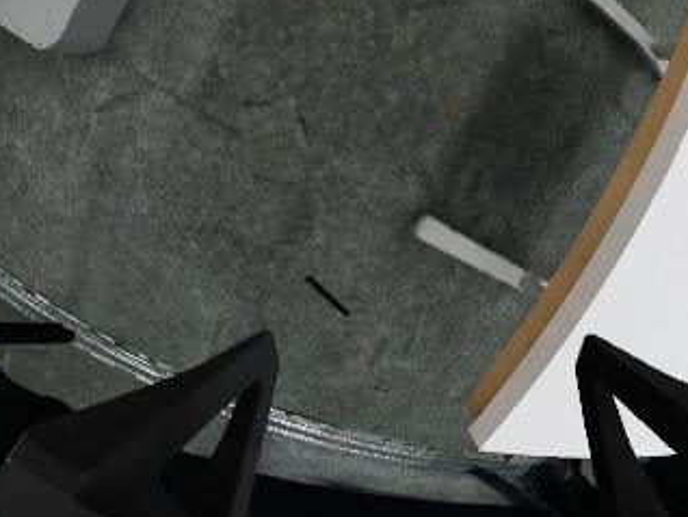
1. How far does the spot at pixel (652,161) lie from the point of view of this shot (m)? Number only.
0.201
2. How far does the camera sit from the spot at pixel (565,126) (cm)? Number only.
91.6
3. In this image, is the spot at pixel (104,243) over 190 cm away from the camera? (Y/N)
N
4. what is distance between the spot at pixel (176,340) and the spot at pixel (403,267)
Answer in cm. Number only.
64.3
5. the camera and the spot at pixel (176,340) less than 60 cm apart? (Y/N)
N
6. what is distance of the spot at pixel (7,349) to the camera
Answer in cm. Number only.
98.7
